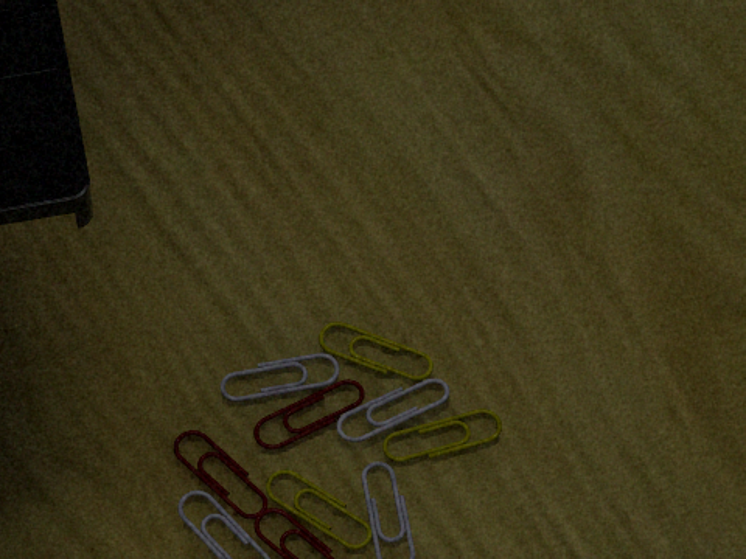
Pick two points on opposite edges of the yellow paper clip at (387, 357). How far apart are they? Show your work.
True span ≈ 2.9 cm
Opposite edges: (320, 332), (431, 374)
Span in the image = √((431 − 320)² + (374 − 332)²) = 119 px
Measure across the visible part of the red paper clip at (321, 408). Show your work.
True span ≈ 2.9 cm
Opposite edges: (255, 440), (363, 389)
Span in the image = √((363 − 255)² + (440 − 389)²) = 119 px
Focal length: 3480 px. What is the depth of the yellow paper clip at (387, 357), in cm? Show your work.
Distance = focal length × true span / span in the image = 3480 × 2.9 / 119 = 84.8 cm
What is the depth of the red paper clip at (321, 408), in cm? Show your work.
Distance = focal length × true span / span in the image = 3480 × 2.9 / 119 = 84.8 cm
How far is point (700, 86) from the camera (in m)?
0.856
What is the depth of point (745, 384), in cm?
81.5
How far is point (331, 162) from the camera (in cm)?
85.0
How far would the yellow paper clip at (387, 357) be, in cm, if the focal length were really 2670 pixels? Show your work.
Distance = focal length × true span / span in the image = 2670 × 2.9 / 119 = 65.1 cm
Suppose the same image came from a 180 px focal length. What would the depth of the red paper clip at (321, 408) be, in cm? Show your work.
Distance = focal length × true span / span in the image = 180 × 2.9 / 119 = 4.4 cm
